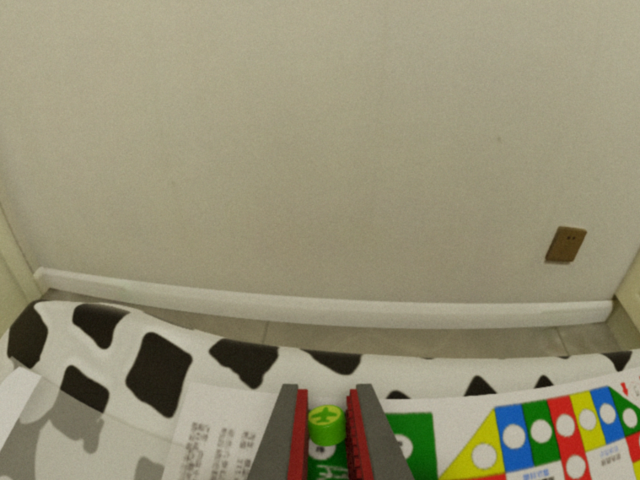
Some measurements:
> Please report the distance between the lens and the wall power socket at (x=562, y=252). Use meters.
Somewhere near 0.626 meters.
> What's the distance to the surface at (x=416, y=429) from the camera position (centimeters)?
I'd estimate 10.2 centimeters.
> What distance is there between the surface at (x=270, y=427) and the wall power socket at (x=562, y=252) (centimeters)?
roughly 79.9 centimeters
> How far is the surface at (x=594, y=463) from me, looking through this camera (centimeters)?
The surface at (x=594, y=463) sits about 7.7 centimeters away.
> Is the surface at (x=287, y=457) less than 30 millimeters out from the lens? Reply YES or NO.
NO.
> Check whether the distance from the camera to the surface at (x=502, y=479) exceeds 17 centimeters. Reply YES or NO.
NO.
